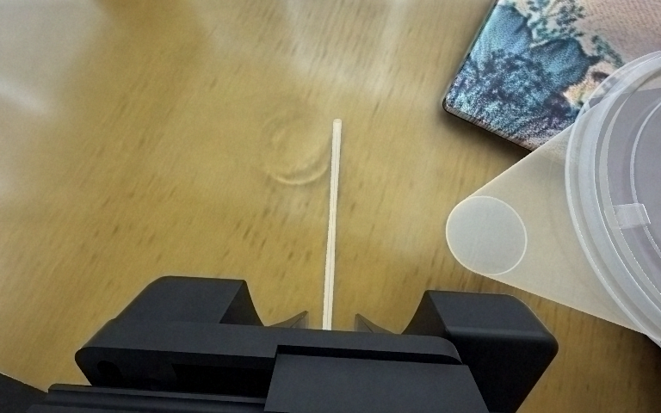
> find the forward offset of the long thin white strip at [334, 188] from the fingertips along the gripper's axis
[centimetres] Leave out the unit.
6.5
> Tell me whether the point at [79, 113] or the point at [198, 165] is closer to the end effector's fingertips.
point at [198, 165]
> sideways move needed to align with the point at [367, 167]? [centimetres]
2.6 to the right
